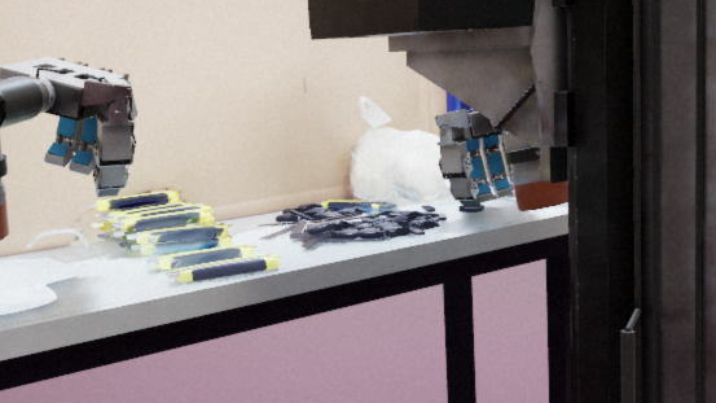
**Who's closer to the camera, the white plastic bag near column 417, row 166 or the point at column 589, row 185?
A. the point at column 589, row 185
B. the white plastic bag near column 417, row 166**
A. the point at column 589, row 185

**how far away is the point at column 180, row 214 from the camera in this shot
A. 0.31 metres
B. 0.65 metres
C. 1.37 metres**
C. 1.37 metres

**Could you estimate how far the point at column 468, row 288 is from the camera?
A. 1.93 metres
B. 4.19 metres**
A. 1.93 metres

**In this picture, how far from the camera is the point at column 537, row 193?
A. 5.74 metres
B. 2.67 metres
C. 1.24 metres**
C. 1.24 metres

**How far from the camera would you say the point at column 70, row 144 is?
A. 12.07 metres
B. 5.68 metres
C. 2.67 metres
D. 1.26 metres**
D. 1.26 metres

**Compute the depth of the point at column 61, row 141 in camera coordinates.
A. 0.75 metres
B. 1.25 metres**
B. 1.25 metres

**How far from the white plastic bag near column 417, row 166 is the point at column 61, row 141?
A. 2.16 metres
B. 0.61 metres
C. 0.32 metres
D. 1.15 metres**
B. 0.61 metres

